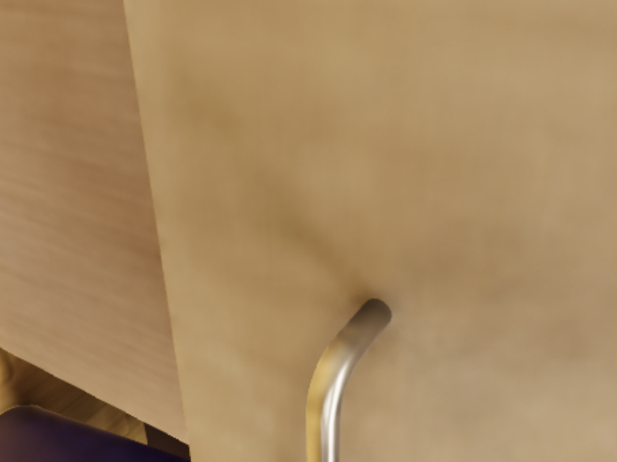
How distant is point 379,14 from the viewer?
120 mm

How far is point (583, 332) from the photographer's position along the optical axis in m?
0.126

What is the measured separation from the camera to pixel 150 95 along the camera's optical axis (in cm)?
16.3

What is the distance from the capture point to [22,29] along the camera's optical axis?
1.147 feet

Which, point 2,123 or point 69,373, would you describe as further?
point 69,373

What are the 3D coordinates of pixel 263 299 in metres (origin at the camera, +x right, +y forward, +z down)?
(-0.013, 0.173, 0.020)

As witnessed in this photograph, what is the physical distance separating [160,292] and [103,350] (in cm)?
10.6

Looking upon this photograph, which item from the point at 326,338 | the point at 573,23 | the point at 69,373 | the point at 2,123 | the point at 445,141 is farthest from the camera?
the point at 69,373

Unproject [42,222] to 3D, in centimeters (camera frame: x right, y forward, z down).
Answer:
(-18.9, 42.5, -0.6)

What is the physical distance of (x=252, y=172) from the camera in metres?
0.155

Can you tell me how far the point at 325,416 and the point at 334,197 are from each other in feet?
0.168

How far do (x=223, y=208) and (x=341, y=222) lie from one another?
0.123 feet

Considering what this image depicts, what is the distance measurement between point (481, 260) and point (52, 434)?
92.5cm

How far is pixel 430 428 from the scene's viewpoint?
0.160 meters

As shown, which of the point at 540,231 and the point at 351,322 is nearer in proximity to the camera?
the point at 540,231

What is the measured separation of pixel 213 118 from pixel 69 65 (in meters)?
0.227

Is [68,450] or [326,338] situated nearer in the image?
[326,338]

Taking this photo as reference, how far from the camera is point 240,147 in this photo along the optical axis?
15.4 centimetres

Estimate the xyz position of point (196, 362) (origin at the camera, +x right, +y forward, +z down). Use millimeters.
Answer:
(-38, 204, 45)

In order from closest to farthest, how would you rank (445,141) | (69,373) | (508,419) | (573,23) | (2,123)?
(573,23), (445,141), (508,419), (2,123), (69,373)

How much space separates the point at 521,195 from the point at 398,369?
0.061 m

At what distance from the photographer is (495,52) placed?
0.112 metres

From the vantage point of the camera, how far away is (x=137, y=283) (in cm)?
39.6
